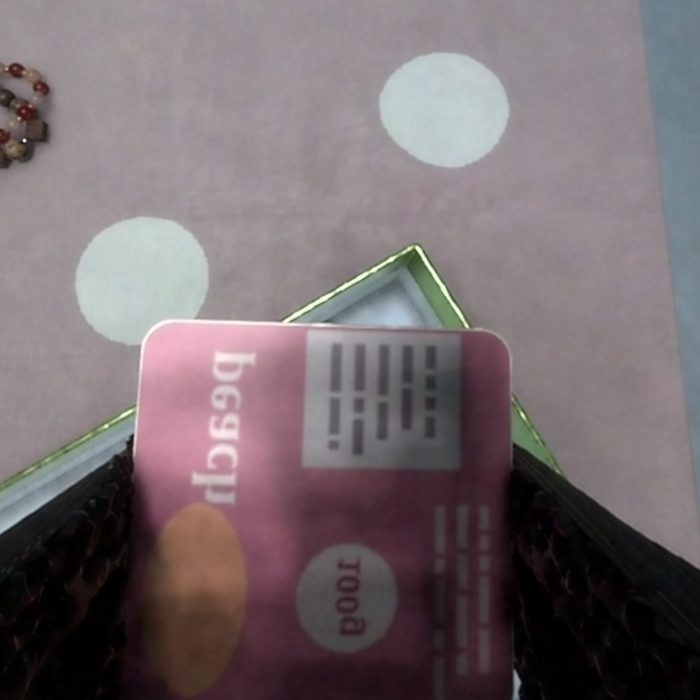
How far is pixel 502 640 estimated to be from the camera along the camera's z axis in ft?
0.285

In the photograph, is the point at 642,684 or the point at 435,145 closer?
the point at 642,684

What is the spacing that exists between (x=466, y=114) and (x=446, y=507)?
0.242m

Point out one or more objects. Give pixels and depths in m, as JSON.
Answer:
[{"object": "yoghurt cup", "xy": [252, 494], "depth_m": 0.083}]

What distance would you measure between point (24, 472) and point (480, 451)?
17.1cm

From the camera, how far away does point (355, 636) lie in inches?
3.37

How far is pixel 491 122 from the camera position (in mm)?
257

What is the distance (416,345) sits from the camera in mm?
83

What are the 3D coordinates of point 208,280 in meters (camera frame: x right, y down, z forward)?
(-0.076, -0.043, 0.257)

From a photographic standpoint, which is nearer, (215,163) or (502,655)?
(502,655)

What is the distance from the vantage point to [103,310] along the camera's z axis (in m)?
0.257

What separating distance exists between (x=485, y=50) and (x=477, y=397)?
259 millimetres

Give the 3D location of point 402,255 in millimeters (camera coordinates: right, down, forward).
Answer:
(20, -40, 183)

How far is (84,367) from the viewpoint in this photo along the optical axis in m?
0.258

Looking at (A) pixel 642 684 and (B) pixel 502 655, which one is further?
(B) pixel 502 655

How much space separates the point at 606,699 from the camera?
0.221ft

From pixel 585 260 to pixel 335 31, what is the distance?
0.194 metres

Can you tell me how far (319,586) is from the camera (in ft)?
0.278
